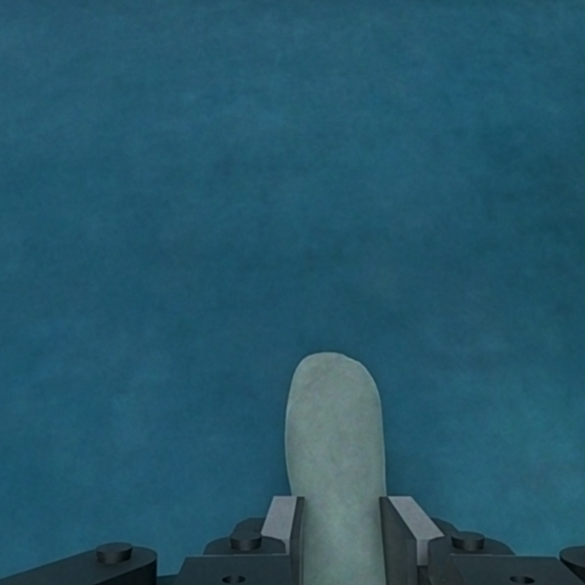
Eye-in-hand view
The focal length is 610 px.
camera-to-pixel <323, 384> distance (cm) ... 14
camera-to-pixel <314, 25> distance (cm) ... 29
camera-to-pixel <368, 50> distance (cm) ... 28
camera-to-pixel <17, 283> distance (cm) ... 22
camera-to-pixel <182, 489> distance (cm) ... 18
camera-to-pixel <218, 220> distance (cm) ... 23
